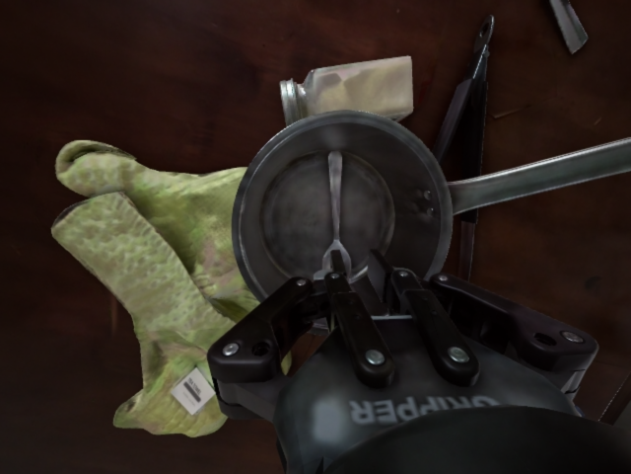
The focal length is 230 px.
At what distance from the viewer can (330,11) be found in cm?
20.2

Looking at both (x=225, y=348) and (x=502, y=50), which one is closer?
(x=225, y=348)

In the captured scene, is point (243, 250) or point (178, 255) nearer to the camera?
point (243, 250)

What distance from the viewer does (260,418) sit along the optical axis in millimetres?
81

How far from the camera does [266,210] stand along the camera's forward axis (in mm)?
220

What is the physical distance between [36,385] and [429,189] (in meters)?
0.48

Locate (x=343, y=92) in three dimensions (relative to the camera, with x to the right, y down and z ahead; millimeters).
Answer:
(22, -112, 179)

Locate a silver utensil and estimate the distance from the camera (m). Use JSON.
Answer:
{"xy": [570, 24], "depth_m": 0.206}

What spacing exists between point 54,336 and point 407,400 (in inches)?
15.25

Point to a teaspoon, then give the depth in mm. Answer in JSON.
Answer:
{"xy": [334, 190], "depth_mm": 219}

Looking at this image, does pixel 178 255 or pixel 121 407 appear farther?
pixel 121 407

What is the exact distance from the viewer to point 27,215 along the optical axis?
0.23m

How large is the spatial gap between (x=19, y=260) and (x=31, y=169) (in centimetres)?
9.9

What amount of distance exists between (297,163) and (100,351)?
315 millimetres

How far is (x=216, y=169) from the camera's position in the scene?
0.752 ft

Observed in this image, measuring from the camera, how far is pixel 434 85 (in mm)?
219

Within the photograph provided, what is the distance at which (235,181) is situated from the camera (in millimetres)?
222

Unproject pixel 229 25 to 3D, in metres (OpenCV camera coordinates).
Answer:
(-0.076, -0.185, 0.202)

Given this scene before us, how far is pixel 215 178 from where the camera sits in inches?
8.60
